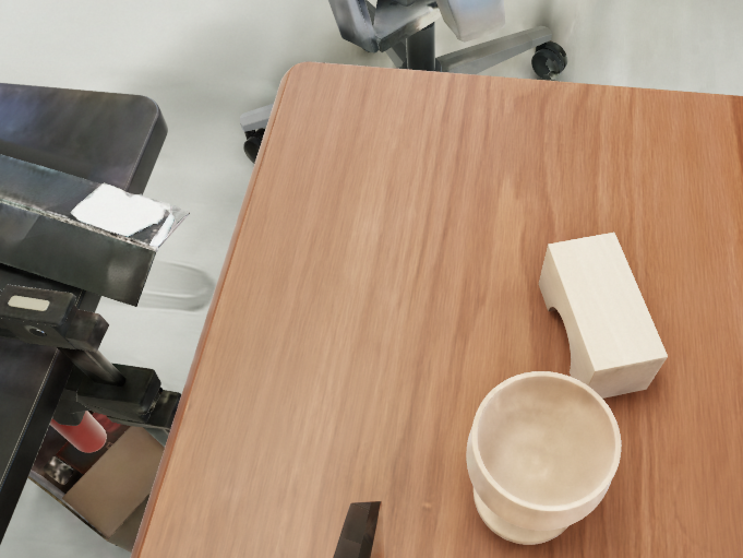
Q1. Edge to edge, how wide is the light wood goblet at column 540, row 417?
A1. roughly 4.5cm

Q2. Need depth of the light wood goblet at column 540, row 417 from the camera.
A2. roughly 23.1cm

